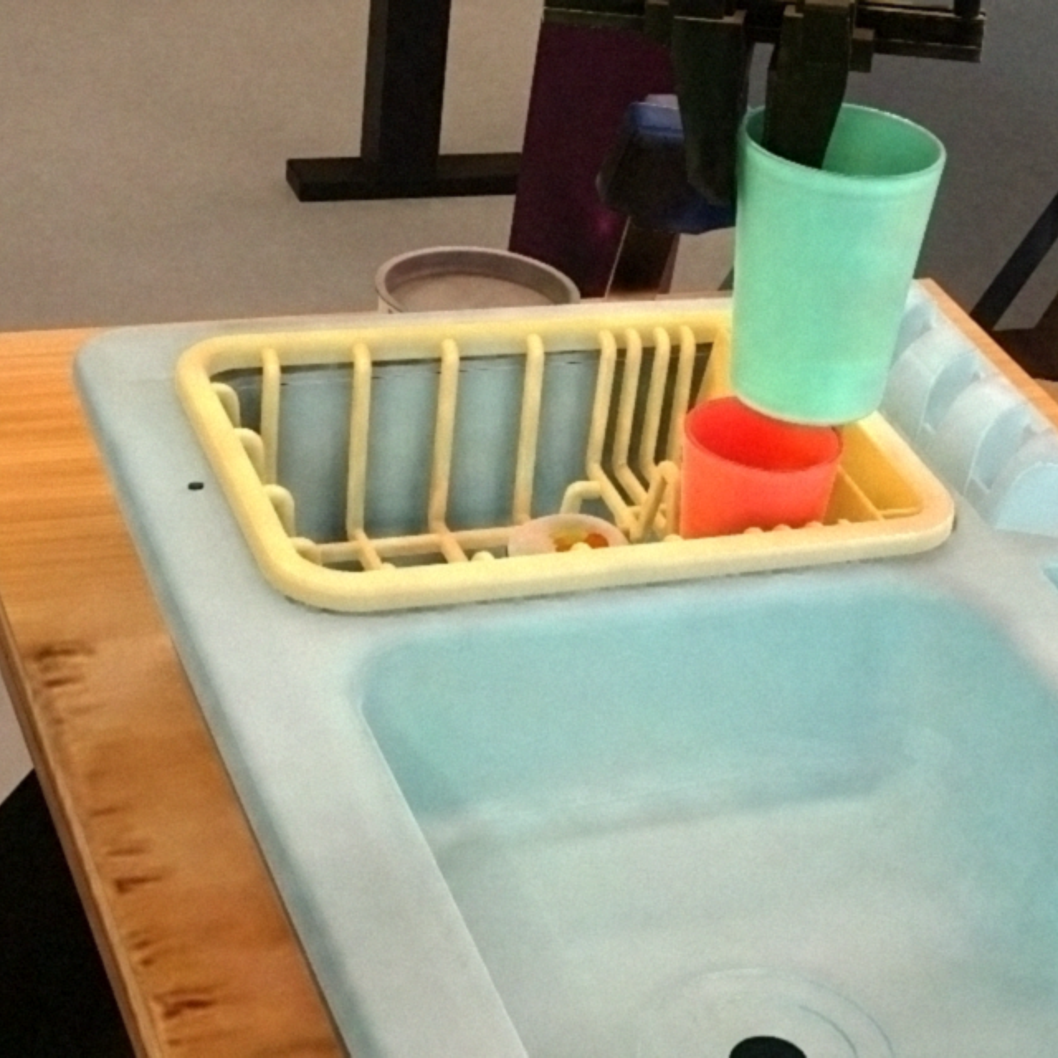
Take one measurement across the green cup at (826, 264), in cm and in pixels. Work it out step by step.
True span ≈ 4.3 cm
Endpoints: (735, 259), (913, 269)
Span in pixels = √((913 − 735)² + (269 − 259)²) = 178 px
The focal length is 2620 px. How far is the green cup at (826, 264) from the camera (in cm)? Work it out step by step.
Distance = focal length × true span ÷ span in pixels = 2620 × 4.3 ÷ 178 = 63.3 cm
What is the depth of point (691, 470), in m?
0.686
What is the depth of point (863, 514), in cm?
69.6
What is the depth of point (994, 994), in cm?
62.2
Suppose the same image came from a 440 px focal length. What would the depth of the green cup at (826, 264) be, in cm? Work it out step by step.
Distance = focal length × true span ÷ span in pixels = 440 × 4.3 ÷ 178 = 10.6 cm
